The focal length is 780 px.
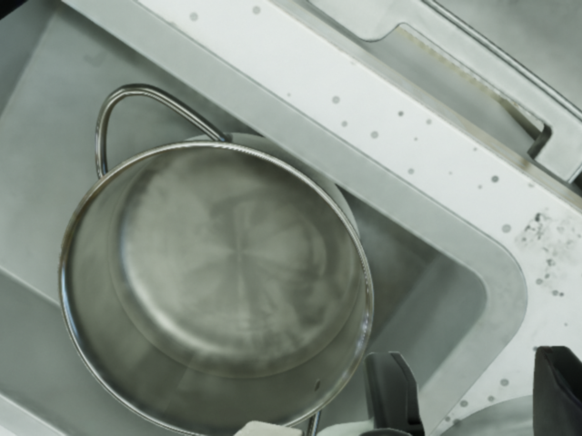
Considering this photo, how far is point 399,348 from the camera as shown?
0.344 meters

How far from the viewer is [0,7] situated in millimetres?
40

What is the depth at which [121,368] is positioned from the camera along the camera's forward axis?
1.122ft

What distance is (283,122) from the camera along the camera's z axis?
28.1 cm

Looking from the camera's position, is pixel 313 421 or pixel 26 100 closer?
pixel 313 421

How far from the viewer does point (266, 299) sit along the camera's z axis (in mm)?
375

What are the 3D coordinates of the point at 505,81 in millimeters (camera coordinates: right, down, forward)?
(109, -69, 397)

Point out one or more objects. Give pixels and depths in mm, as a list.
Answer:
- silver pot [220,257]: 372 mm

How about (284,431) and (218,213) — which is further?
(218,213)

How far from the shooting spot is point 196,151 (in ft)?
1.171

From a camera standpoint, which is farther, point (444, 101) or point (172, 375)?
point (444, 101)

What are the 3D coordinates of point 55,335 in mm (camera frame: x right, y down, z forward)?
(-113, 57, 373)

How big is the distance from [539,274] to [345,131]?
0.089 metres

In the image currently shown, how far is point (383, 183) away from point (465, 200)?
30 millimetres

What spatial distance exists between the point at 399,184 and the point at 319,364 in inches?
4.22

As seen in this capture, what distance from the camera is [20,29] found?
33.3 centimetres

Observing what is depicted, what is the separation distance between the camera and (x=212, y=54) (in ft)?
0.909

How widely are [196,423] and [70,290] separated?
7.9 centimetres
